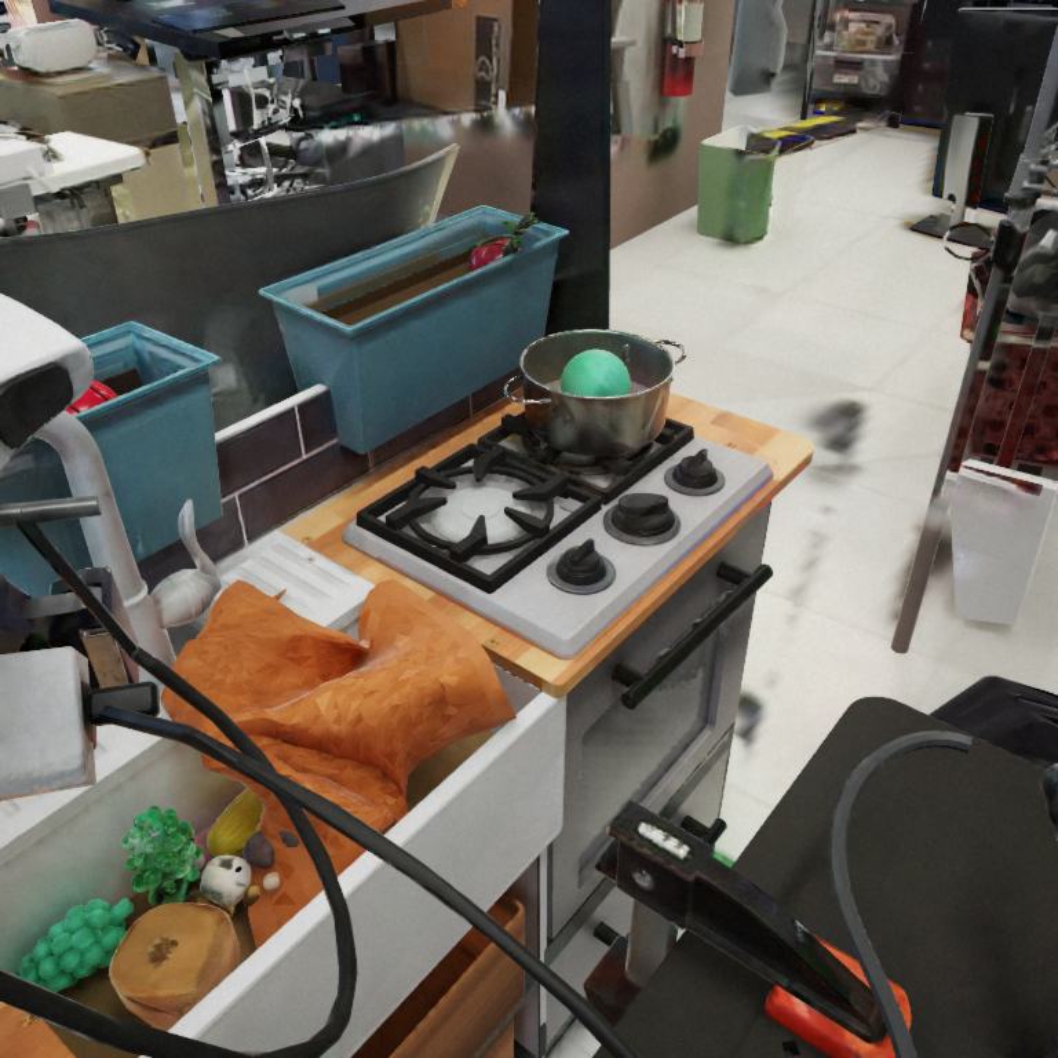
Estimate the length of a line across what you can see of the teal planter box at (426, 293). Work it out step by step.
Real size ≈ 14.6 cm
Opposite edges: (403, 235), (467, 395)
Apparent size = √((467 - 403)² + (395 - 235)²) = 172 px
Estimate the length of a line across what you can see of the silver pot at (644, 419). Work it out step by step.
Real size ≈ 12.7 cm
Opposite edges: (515, 376), (667, 406)
Apparent size = √((667 - 515)² + (406 - 376)²) = 155 px
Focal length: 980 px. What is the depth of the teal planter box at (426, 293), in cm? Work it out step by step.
Depth = focal length · real size / apparent size = 980 · 14.6 / 172 = 83.2 cm
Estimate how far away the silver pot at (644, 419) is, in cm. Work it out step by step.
Depth = focal length · real size / apparent size = 980 · 12.7 / 155 = 80.3 cm
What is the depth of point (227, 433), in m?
0.702
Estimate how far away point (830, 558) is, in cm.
168.6
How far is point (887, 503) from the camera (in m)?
1.823
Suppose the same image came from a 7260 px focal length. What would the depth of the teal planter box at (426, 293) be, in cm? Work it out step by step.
Depth = focal length · real size / apparent size = 7260 · 14.6 / 172 = 616.3 cm
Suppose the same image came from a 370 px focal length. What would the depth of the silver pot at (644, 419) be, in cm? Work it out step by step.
Depth = focal length · real size / apparent size = 370 · 12.7 / 155 = 30.3 cm
